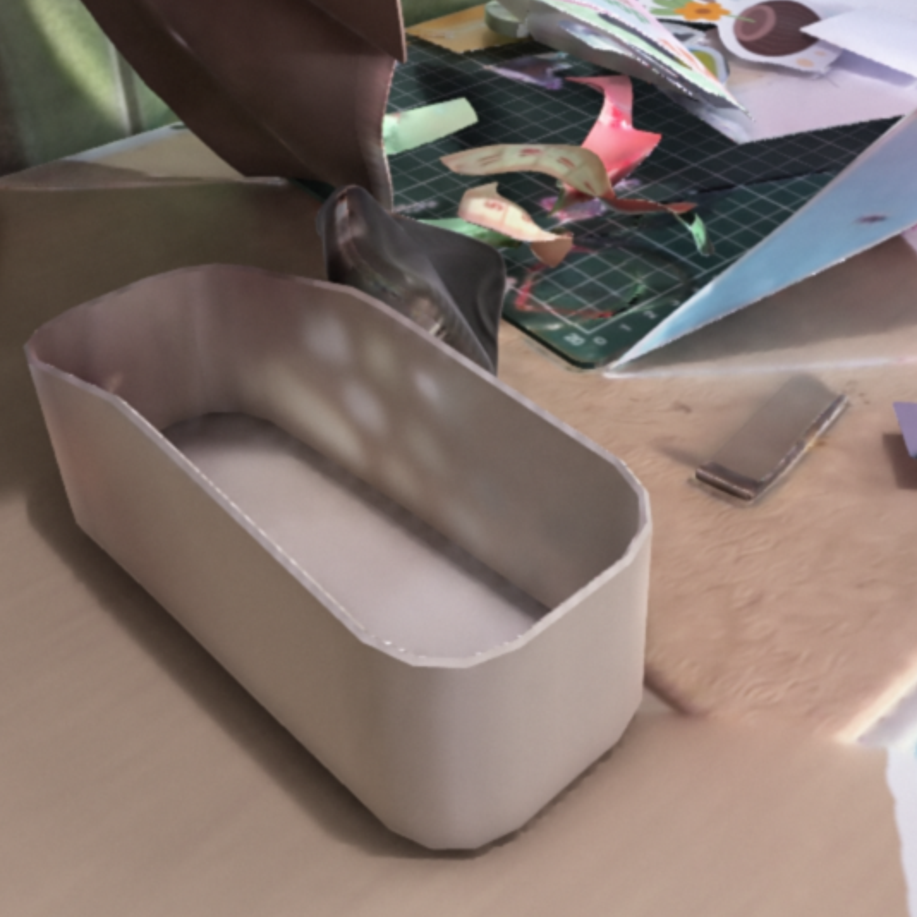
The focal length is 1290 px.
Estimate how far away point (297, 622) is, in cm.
22.1
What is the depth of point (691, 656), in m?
0.274
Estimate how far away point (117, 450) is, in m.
0.252
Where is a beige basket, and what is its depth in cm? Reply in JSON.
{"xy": [316, 447], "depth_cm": 31.8}
